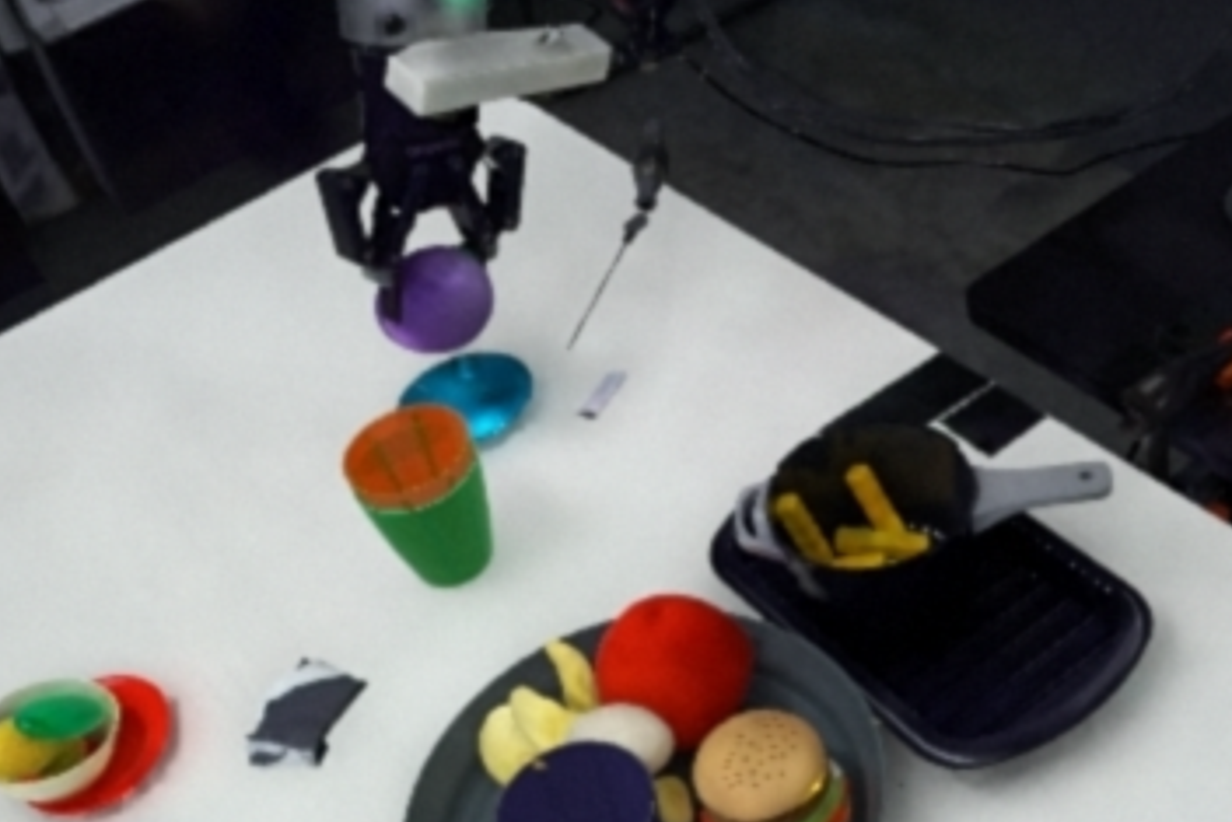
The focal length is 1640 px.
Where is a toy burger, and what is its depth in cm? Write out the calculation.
Pixel: (761, 820)
Edge pixels: (703, 805), (842, 777)
Size in the image = sqrt((842 - 703)^2 + (805 - 777)^2) = 142 px
True size ≈ 7.2 cm
Depth = focal length * true size / size in the image = 1640 * 7.2 / 142 = 83.2 cm
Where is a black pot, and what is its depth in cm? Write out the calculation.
Pixel: (939, 585)
Edge pixels: (854, 423), (979, 569)
Size in the image = sqrt((979 - 854)^2 + (569 - 423)^2) = 192 px
True size ≈ 11.0 cm
Depth = focal length * true size / size in the image = 1640 * 11.0 / 192 = 94.0 cm
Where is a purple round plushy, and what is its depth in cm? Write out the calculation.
Pixel: (442, 278)
Edge pixels: (434, 244), (434, 353)
Size in the image = 353 - 244 = 109 px
True size ≈ 6.9 cm
Depth = focal length * true size / size in the image = 1640 * 6.9 / 109 = 103.8 cm
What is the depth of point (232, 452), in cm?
115.7
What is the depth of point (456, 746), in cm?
88.5
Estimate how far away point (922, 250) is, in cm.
248.9
